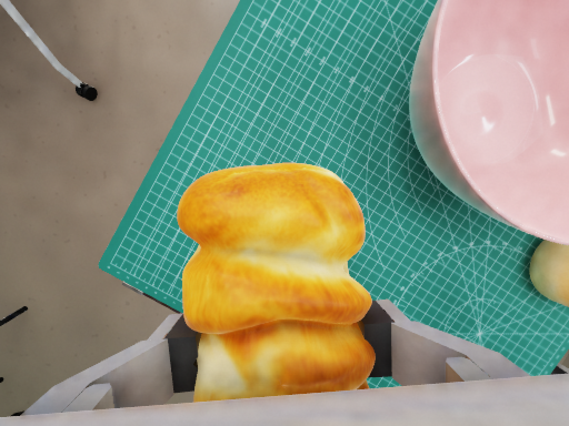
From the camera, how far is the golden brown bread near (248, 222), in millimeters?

Looks like 60 millimeters.

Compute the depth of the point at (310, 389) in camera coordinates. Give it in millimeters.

61 millimeters, roughly.

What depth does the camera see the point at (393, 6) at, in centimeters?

It's roughly 20.4 centimeters from the lens.

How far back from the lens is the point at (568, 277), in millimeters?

Roughly 197 millimeters.

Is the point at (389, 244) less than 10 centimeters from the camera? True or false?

False

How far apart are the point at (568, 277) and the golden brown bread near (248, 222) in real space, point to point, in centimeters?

About 29.0 centimeters, straight-line.

